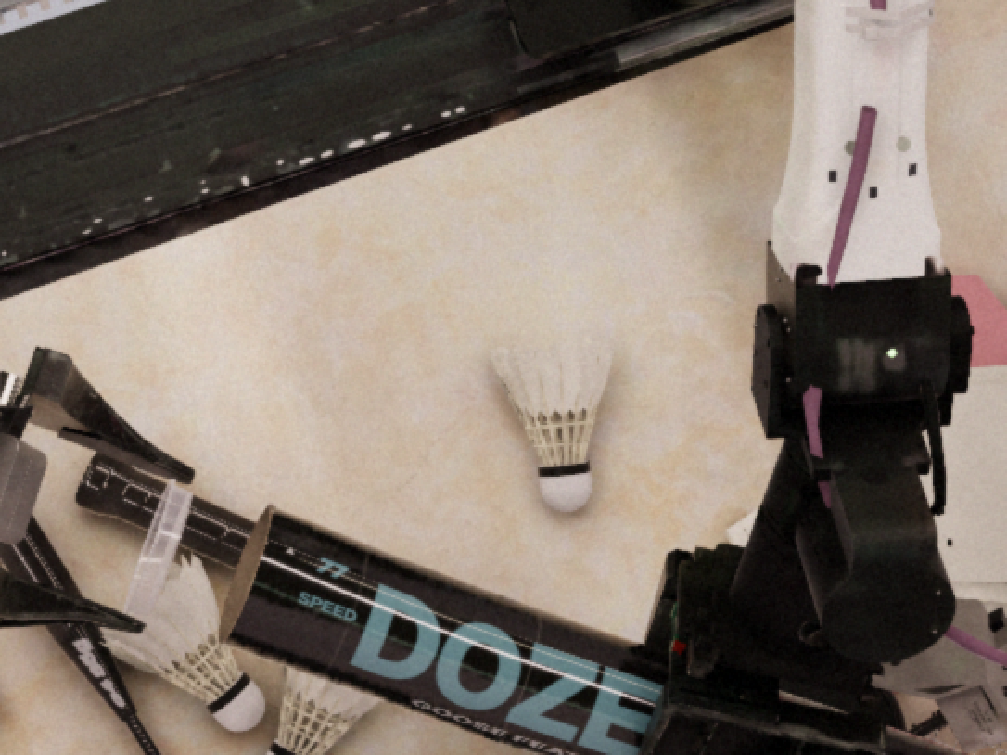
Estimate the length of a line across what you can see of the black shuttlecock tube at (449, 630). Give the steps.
Actual size: about 6.4 cm
Edges: (418, 714), (468, 582)
Size in the image = sqrt((468 - 418)^2 + (714 - 582)^2) = 141 px
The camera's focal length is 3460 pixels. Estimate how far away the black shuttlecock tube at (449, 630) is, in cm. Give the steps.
Depth = focal length * actual size / size in the image = 3460 * 6.4 / 141 = 157.0 cm
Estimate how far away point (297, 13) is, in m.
1.813
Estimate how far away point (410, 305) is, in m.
1.793
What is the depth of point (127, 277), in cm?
179.0
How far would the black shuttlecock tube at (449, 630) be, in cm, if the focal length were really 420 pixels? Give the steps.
Depth = focal length * actual size / size in the image = 420 * 6.4 / 141 = 19.1 cm
